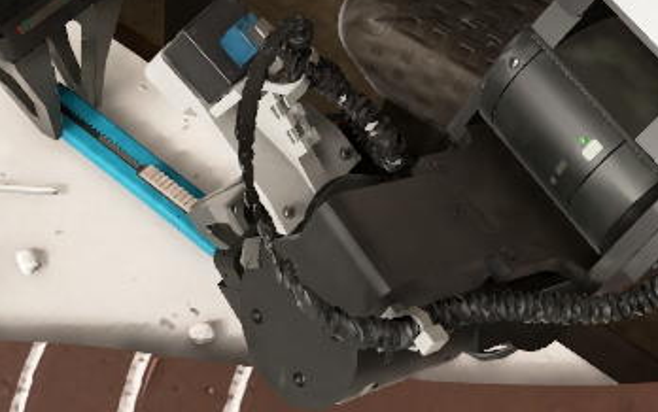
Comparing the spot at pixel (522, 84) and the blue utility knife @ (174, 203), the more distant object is the blue utility knife @ (174, 203).
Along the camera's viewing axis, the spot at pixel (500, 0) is 701mm out.
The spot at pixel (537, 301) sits 360mm from the camera.
